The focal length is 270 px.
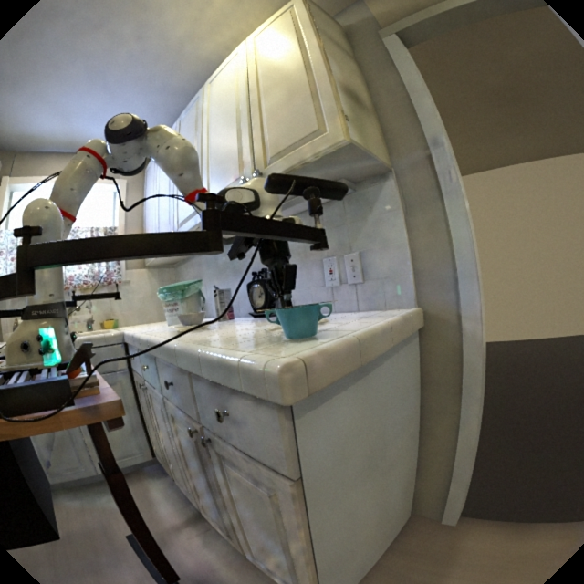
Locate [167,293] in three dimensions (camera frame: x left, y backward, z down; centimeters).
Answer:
(63.9, -126.1, 0.7)

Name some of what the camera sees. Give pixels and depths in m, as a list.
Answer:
- cabinet door (295,117): 0.720 m
- counter door (268,531): 0.451 m

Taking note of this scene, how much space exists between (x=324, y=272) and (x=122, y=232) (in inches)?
69.42

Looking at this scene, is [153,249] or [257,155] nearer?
[153,249]

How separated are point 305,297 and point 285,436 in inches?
31.76

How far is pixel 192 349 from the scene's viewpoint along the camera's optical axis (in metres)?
0.562

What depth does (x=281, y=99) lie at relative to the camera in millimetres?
754

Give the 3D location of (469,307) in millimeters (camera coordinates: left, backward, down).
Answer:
(-528, -669, 48)

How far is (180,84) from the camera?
1234 millimetres

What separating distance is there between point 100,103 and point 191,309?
1569mm

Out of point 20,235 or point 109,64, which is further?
point 109,64

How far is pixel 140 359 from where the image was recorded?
1.055 m

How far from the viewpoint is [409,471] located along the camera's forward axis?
73.1 cm

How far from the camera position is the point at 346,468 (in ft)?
1.531

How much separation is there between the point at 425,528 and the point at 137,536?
1057mm

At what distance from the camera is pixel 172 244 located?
0.882ft

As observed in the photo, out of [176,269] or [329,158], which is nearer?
[329,158]

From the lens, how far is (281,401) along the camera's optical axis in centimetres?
35.0
